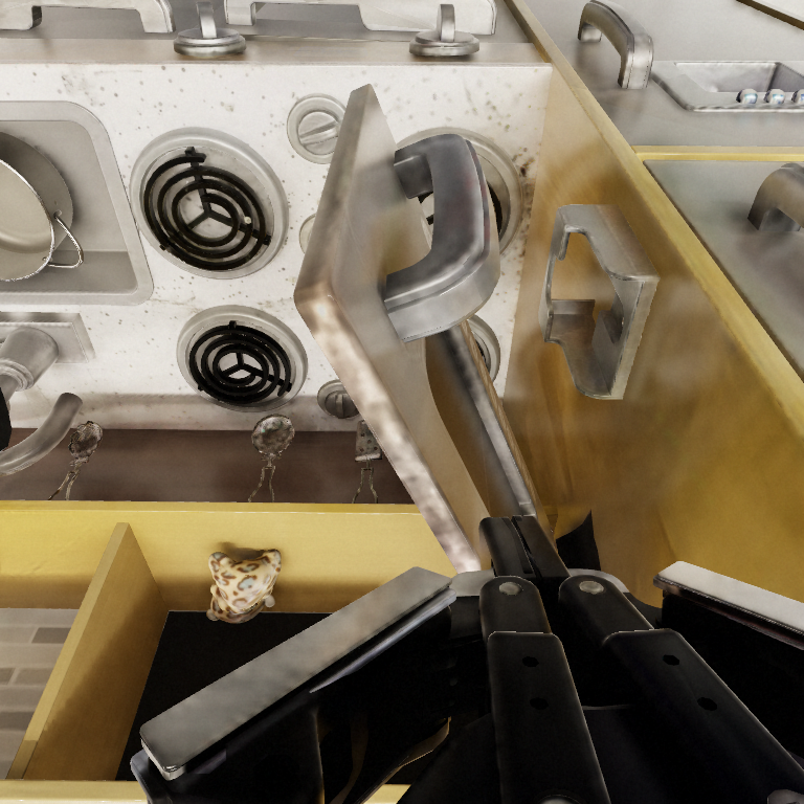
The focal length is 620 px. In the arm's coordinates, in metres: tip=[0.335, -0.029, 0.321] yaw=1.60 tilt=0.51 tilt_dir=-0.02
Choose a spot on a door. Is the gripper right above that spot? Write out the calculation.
Door: at (420, 362)
Spot straight below the gripper: (447, 98)
Gap right in the image ≈ -0.024 m
Gap up in the image ≈ 0.024 m, ignoring height (the point only appears below the landing spot because of the viewpoint)
Image right, in the arm's axes = (cos(yaw), sin(yaw)) = (cos(1.60), sin(1.60)) = (-0.029, 1.000)
Image up, in the arm's axes = (-sin(yaw), cos(yaw)) = (-1.000, -0.029)
Move = gap right × image right + gap up × image up = -0.024 × (-0.029, 1.000) + 0.024 × (-1.000, -0.029) = (-0.023, -0.025) m
New position = tip + move = (0.335, -0.029) + (-0.023, -0.025) = (0.312, -0.054) m
Length of the move = √((-0.023)² + (-0.025)²) = 0.034 m
Lined up (within 0.02 m)? 0.034 ≥ 0.02, so no
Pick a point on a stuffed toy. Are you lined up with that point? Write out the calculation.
Stuffed toy: at (240, 598)
Spot straight below the gripper: (447, 98)
Gap right in the image ≈ -0.143 m
Gap up in the image ≈ -0.247 m
Image right, in the arm's axes = (cos(yaw), sin(yaw)) = (cos(1.60), sin(1.60)) = (-0.029, 1.000)
Image up, in the arm's axes = (-sin(yaw), cos(yaw)) = (-1.000, -0.029)
Move = gap right × image right + gap up × image up = -0.143 × (-0.029, 1.000) + (-0.247) × (-1.000, -0.029) = (0.251, -0.136) m
New position = tip + move = (0.335, -0.029) + (0.251, -0.136) = (0.586, -0.165) m
Length of the move = √(0.251² + (-0.136)²) = 0.285 m
Lined up (within 0.02 m)? 0.285 ≥ 0.02, so no
